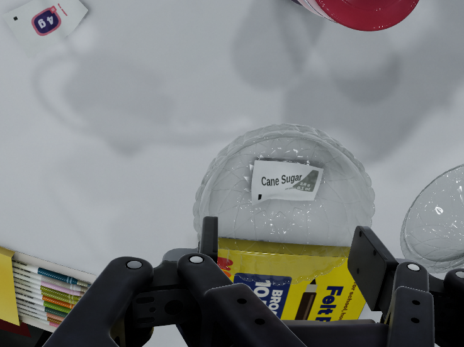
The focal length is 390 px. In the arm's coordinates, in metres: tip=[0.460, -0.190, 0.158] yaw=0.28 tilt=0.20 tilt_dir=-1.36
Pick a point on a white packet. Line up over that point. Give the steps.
White packet: at (300, 183)
Spot straight below the gripper: (267, 135)
Error right in the image ≈ 0.032 m
Error up in the image ≈ -0.038 m
Image right, in the arm's axes = (cos(yaw), sin(yaw)) = (cos(0.28), sin(0.28)) = (0.961, 0.276)
Image up, in the arm's axes = (-sin(yaw), cos(yaw)) = (-0.276, 0.961)
Move = error right × image right + error up × image up = 0.032 × (0.961, 0.276) + (-0.038) × (-0.276, 0.961) = (0.041, -0.028) m
Target = tip + move = (0.460, -0.190) + (0.041, -0.028) = (0.501, -0.218) m
Distance to move = √(0.041² + (-0.028)²) = 0.050 m
Lined up before the move (within 0.02 m)? 0.050 ≥ 0.02, so no
